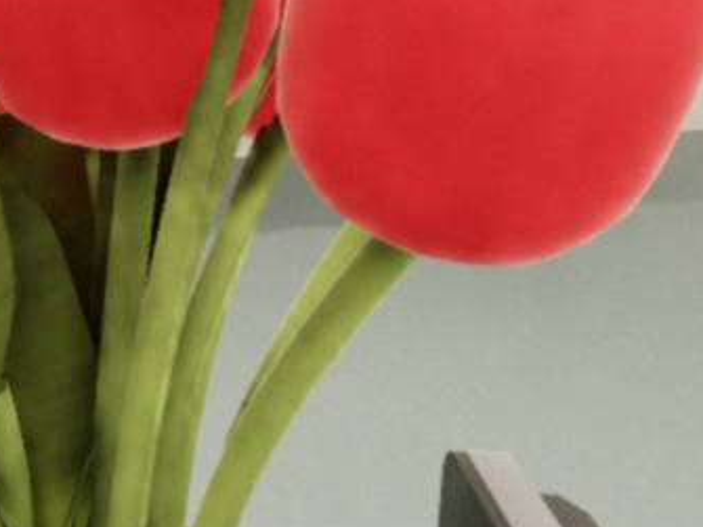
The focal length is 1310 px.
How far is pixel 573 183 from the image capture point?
0.097 meters

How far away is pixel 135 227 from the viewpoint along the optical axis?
13.8 centimetres

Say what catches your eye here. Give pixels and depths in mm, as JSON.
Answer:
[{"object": "red flowers", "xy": [95, 53], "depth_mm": 114}]

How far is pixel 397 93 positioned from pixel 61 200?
0.080 metres

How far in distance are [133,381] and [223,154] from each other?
2.7cm

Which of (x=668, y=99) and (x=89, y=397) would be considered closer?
(x=668, y=99)

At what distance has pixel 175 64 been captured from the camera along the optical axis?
0.118 meters

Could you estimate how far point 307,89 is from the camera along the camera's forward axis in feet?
0.328

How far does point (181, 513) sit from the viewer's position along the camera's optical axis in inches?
6.26

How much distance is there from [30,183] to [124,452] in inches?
1.87

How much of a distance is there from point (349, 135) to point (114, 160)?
6.0 cm

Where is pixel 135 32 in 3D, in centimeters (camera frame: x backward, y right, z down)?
(-11.4, -1.9, -2.0)

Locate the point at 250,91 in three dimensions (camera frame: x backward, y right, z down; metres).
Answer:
(-0.143, -0.011, -0.019)

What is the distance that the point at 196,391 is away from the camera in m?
0.162

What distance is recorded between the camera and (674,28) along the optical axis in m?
0.094

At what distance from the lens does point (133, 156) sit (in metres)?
0.136

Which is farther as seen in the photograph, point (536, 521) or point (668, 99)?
point (536, 521)

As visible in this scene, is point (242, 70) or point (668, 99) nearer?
point (668, 99)
